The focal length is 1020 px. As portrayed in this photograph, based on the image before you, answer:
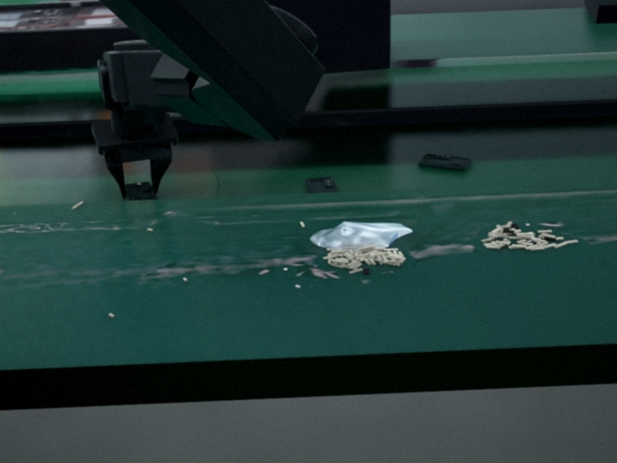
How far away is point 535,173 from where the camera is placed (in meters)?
1.408

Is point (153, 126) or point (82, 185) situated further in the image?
point (82, 185)

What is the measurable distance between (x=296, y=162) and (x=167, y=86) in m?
0.441

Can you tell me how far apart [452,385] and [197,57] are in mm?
390

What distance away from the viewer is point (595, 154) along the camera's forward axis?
1467 mm

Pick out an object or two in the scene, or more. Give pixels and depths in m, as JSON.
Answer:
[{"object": "translucent plastic bag", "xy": [354, 235], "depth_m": 1.183}]

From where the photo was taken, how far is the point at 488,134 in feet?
5.129

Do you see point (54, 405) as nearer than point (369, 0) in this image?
Yes

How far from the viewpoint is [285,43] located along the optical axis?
37.78 inches

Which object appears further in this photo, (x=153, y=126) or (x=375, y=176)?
(x=375, y=176)

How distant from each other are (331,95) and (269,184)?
42.4 centimetres

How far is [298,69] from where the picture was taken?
98.4 cm

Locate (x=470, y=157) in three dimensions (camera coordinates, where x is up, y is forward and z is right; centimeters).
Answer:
(10.6, 147.2, 23.3)

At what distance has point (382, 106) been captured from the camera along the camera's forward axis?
1710mm

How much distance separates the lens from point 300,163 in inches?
58.02

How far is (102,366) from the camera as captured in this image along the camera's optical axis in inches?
37.76

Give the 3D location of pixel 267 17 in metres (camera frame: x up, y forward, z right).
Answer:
(0.195, 0.931, -0.038)

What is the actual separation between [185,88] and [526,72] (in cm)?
100.5
